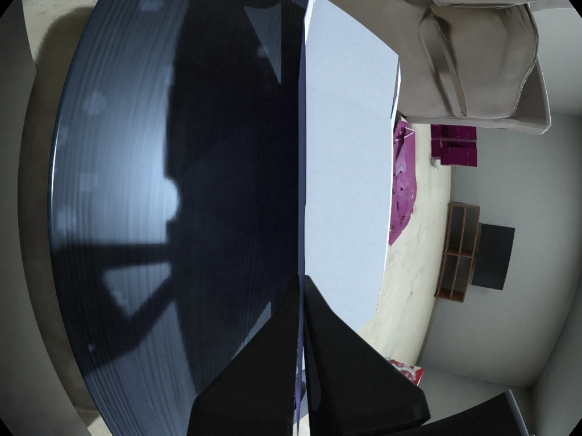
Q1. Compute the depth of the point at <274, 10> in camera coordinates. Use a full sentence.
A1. In camera coordinates, the point at <274, 10> has a depth of 12.7 centimetres.

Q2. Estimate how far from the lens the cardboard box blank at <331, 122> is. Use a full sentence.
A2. The cardboard box blank at <331, 122> is at a depth of 16.8 centimetres.

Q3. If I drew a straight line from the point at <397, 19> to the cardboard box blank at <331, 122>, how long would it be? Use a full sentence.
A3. A straight line from the point at <397, 19> to the cardboard box blank at <331, 122> would be 33.9 centimetres long.

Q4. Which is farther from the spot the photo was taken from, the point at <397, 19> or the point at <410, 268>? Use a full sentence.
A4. Ranking the point at <397, 19> and the point at <410, 268> by depth, the farther comes out as the point at <410, 268>.

